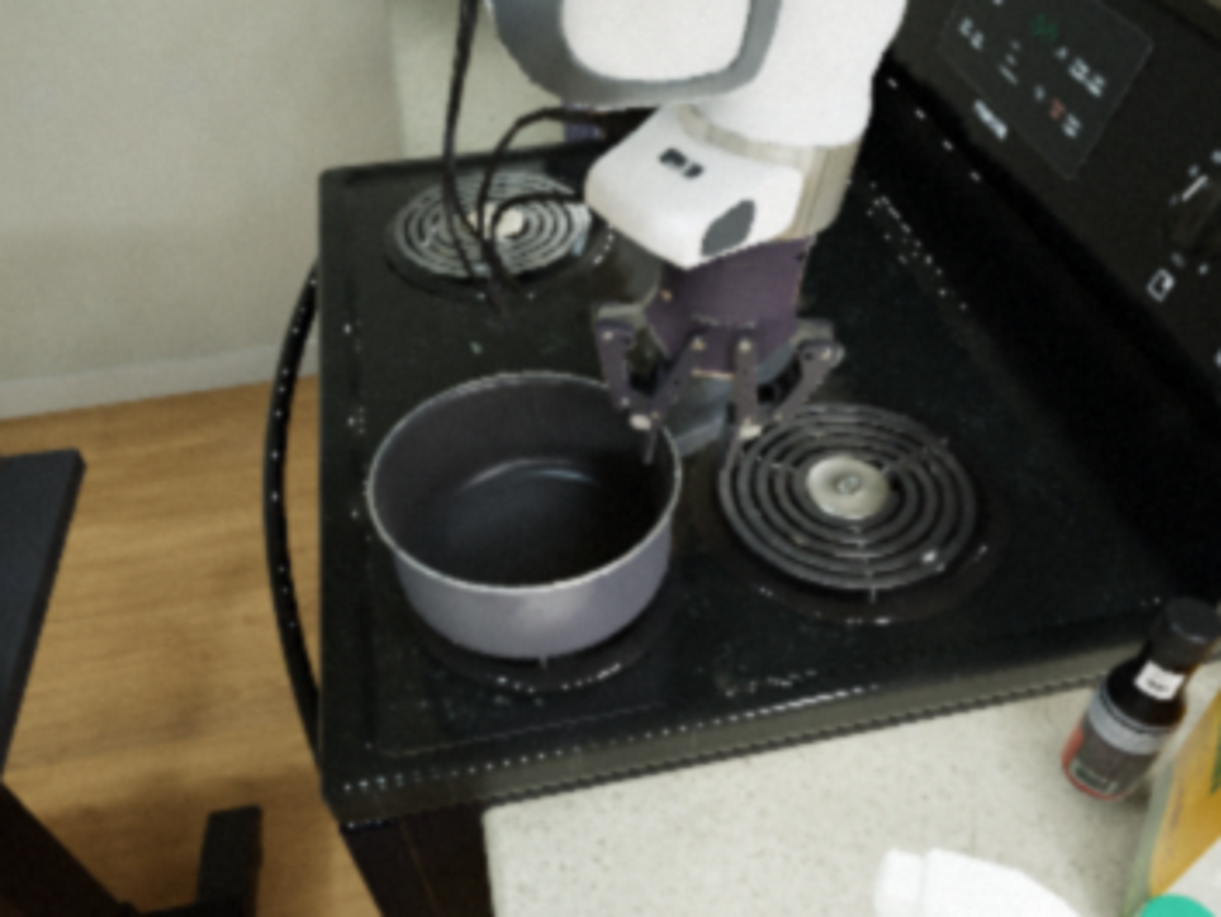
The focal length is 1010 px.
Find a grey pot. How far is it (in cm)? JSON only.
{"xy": [485, 486], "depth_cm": 73.9}
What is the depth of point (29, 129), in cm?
179.5
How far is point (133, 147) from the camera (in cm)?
185.4
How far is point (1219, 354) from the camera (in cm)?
58.9
